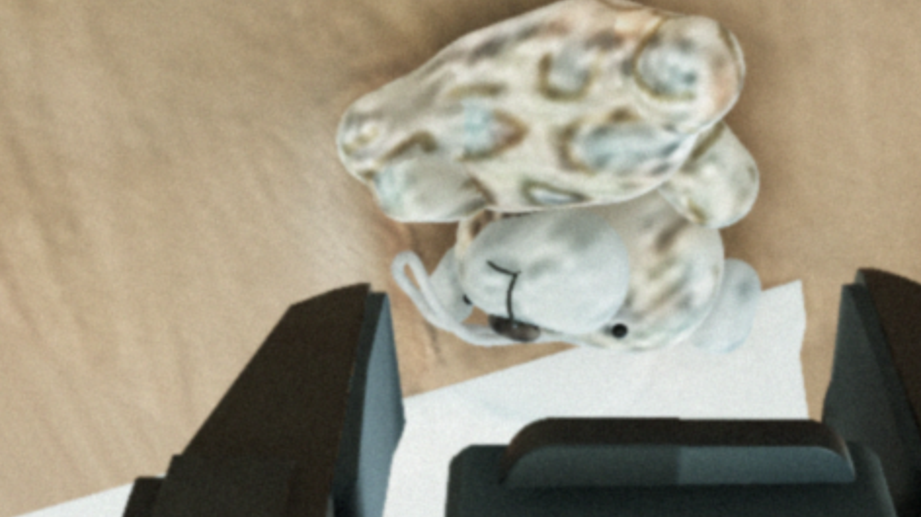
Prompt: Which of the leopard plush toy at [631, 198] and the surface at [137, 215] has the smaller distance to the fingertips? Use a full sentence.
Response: Weighing the leopard plush toy at [631, 198] against the surface at [137, 215], the one closer to the hand is the leopard plush toy at [631, 198].

